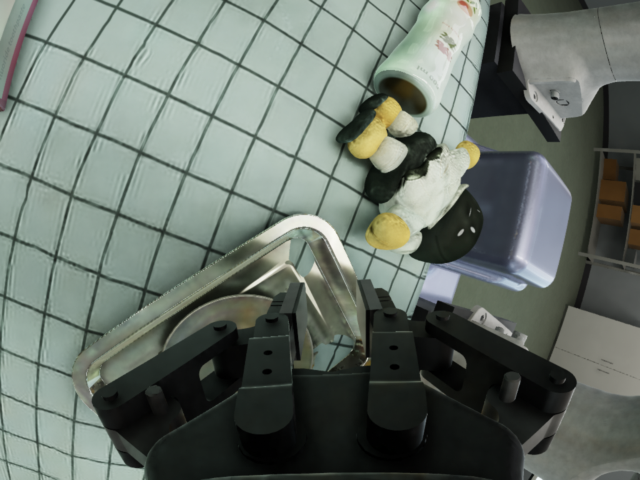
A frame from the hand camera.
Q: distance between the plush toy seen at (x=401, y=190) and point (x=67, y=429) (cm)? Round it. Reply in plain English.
Going straight from the plush toy seen at (x=401, y=190) to point (x=67, y=429) covers 35cm.
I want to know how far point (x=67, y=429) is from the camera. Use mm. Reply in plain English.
The z-distance from the camera to point (x=67, y=429) is 186mm.
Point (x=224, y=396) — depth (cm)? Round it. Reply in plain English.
Seen from the camera, point (x=224, y=396) lies at a depth of 10cm.
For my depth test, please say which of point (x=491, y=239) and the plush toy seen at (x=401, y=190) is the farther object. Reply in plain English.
Of the two, point (x=491, y=239) and the plush toy seen at (x=401, y=190), the farther is point (x=491, y=239).
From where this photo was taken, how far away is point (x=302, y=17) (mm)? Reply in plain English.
The distance between the lens and point (x=302, y=17) is 232mm.
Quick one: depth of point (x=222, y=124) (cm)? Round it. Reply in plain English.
The distance from the camera to point (x=222, y=124) is 22cm.
